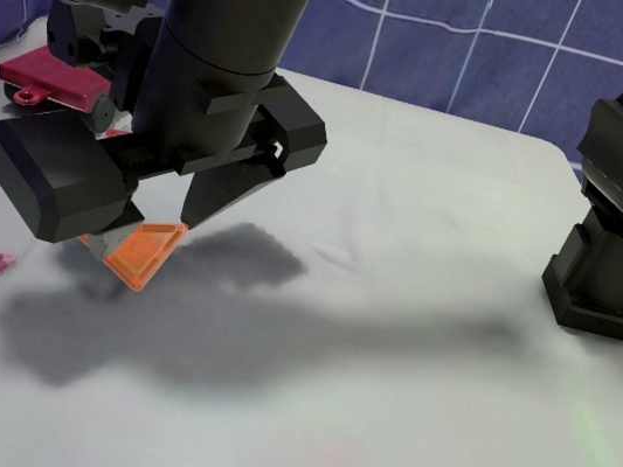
point (610,262) z-depth - 18.0 inches
camera-to-point (587,223) distance - 18.8 inches
Distance (point (587,223), point (579,434)) - 6.1 inches
point (199,293) or point (196,34) farther away - point (199,293)
point (293,100) depth estimate - 16.0 inches
point (45,238) z distance from camera - 11.8 inches
